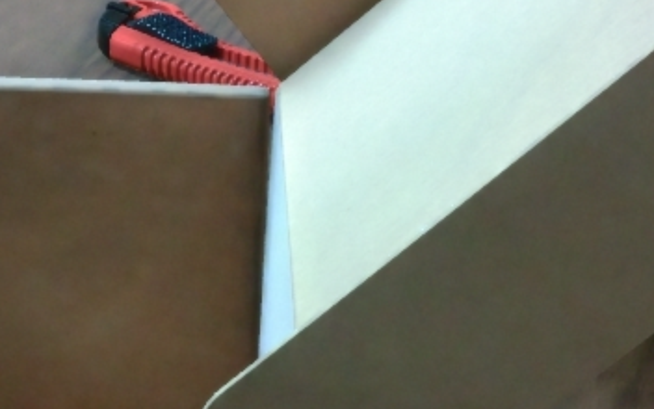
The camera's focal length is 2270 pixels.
What's the depth of the spot at pixel x=508, y=294 in this frame?
a: 26.6 in
b: 12.7 in
Answer: b: 12.7 in
Need the camera-distance difference: the spot at pixel x=49, y=101 minus the spot at pixel x=536, y=93.
a: 2.3 in
b: 3.9 in
Answer: b: 3.9 in
what depth is the spot at pixel x=409, y=73 at
a: 18.3 in
b: 36.9 in
c: 26.0 in
Answer: a: 18.3 in
Can you tell how far the spot at pixel x=363, y=290 is from the camera?
a: 12.5 in
b: 6.2 in
Answer: a: 12.5 in
which one is more distant the spot at pixel x=649, y=389 or the spot at pixel x=285, y=136
a: the spot at pixel x=285, y=136
b: the spot at pixel x=649, y=389
Answer: b: the spot at pixel x=649, y=389
